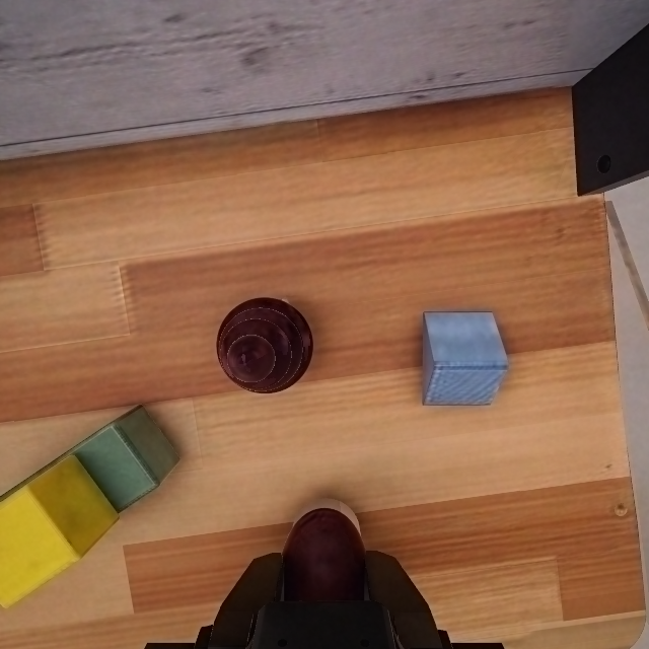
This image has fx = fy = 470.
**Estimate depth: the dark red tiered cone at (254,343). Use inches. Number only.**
5.0

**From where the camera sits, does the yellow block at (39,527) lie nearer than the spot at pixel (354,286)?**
Yes.

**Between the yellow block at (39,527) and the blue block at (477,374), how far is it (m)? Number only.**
0.157

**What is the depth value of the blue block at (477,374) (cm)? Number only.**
18.4

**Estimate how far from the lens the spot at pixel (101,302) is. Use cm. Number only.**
19.7

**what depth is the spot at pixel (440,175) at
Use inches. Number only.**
7.7

